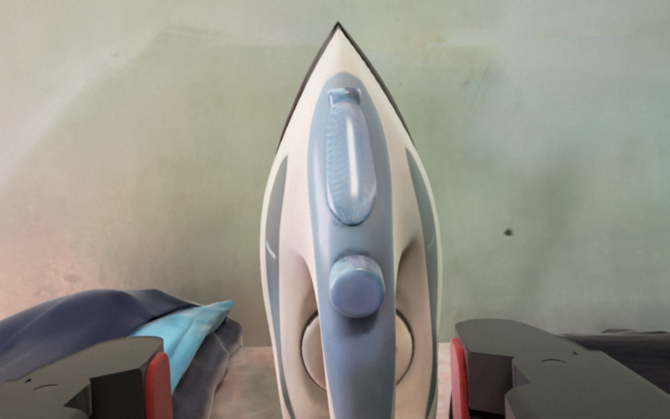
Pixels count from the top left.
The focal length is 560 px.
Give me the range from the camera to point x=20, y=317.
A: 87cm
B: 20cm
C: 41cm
C

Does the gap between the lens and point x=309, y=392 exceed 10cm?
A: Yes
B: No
A

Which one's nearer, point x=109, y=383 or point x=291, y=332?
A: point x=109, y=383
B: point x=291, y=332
A

